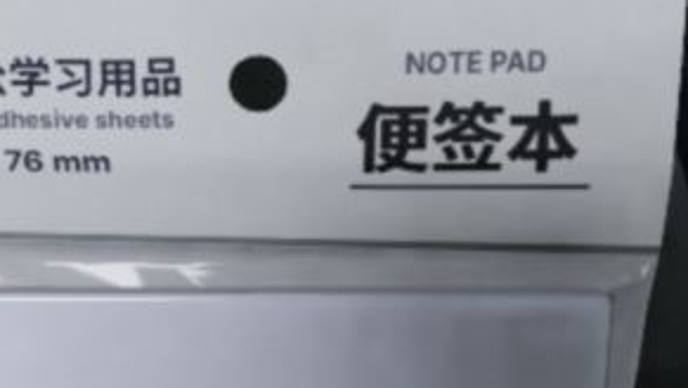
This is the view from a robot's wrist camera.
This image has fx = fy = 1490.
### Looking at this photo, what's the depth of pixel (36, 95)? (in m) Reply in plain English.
Pixel (36, 95) sits 0.154 meters from the camera.

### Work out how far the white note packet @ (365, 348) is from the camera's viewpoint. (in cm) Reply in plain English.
The range from the camera to the white note packet @ (365, 348) is 16.7 centimeters.

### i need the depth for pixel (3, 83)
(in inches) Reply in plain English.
Seen from the camera, pixel (3, 83) lies at a depth of 6.0 inches.

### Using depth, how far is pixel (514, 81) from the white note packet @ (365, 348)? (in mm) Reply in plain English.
The distance from pixel (514, 81) to the white note packet @ (365, 348) is 34 millimeters.

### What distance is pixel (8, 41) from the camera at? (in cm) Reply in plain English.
Pixel (8, 41) sits 15.2 centimeters from the camera.

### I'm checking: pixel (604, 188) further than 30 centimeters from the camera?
No.

